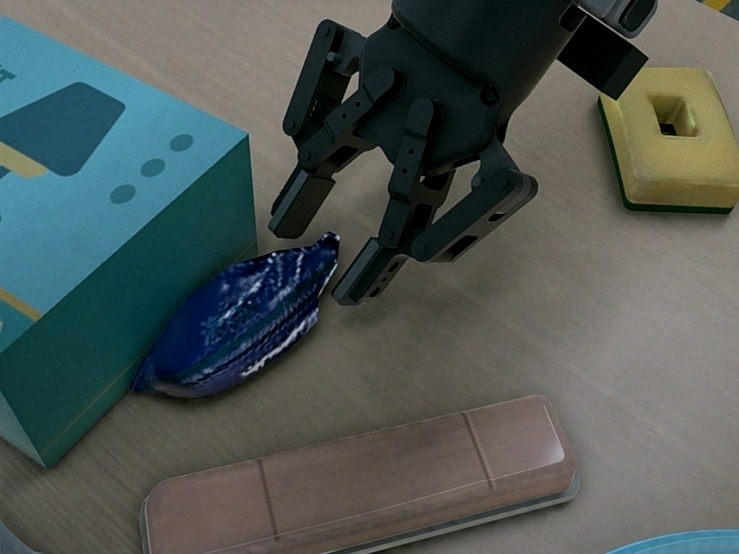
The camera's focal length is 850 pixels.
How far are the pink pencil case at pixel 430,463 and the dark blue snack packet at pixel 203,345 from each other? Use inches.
4.5 inches

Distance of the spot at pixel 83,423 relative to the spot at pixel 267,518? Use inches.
4.0 inches

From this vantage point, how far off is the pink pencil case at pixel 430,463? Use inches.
14.3 inches

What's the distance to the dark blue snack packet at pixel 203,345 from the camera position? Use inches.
15.1 inches

